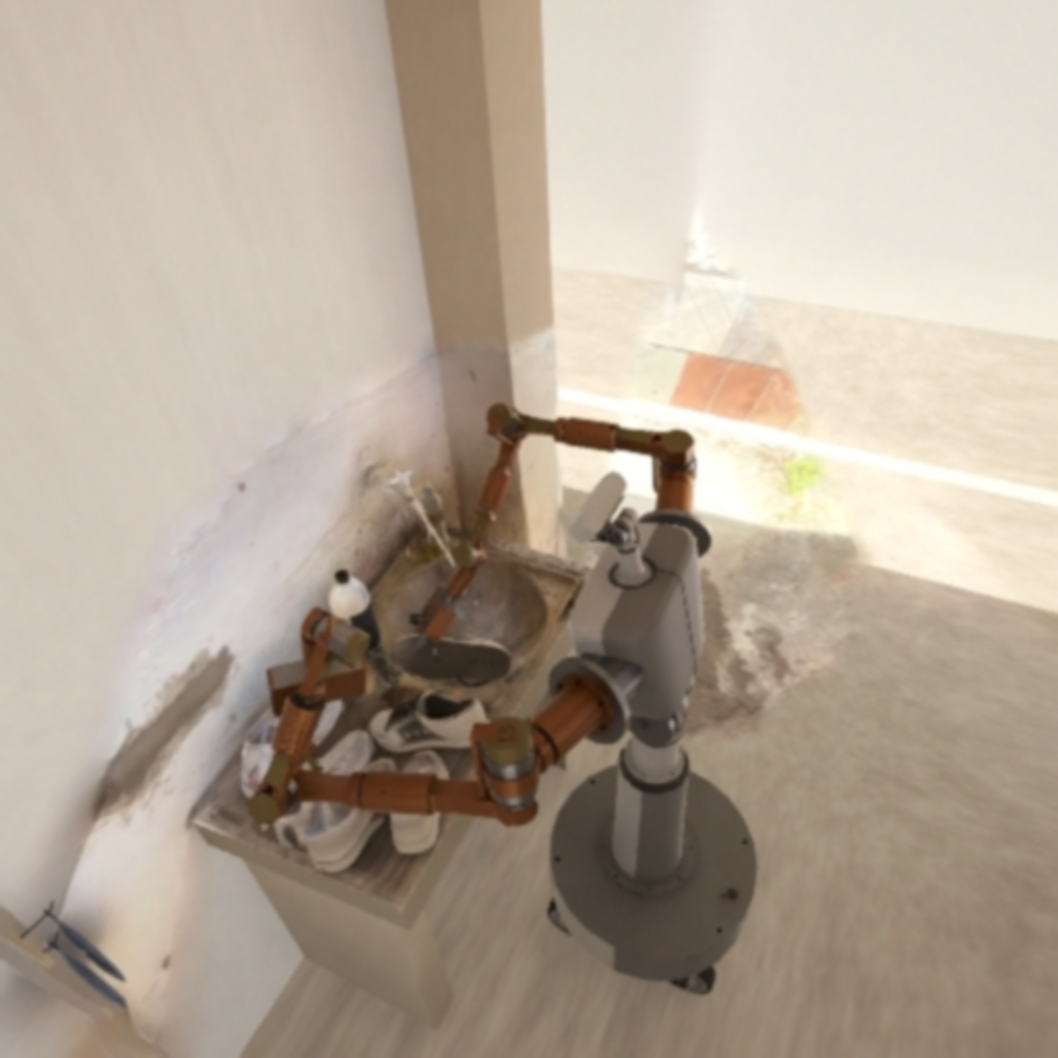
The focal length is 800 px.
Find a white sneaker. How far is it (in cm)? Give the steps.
Position in the image: (408, 732)
Edge pixels: (426, 690), (430, 747)
Size in pixels = sqrt((430 - 426)**2 + (747 - 690)**2) = 57 px
Physical size ~ 13.2 cm
Depth = focal length * physical size / size in pixels = 800 * 13.2 / 57 = 185.3 cm
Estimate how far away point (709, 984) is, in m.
2.058
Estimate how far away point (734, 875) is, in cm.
204.8
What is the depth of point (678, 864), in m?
2.067
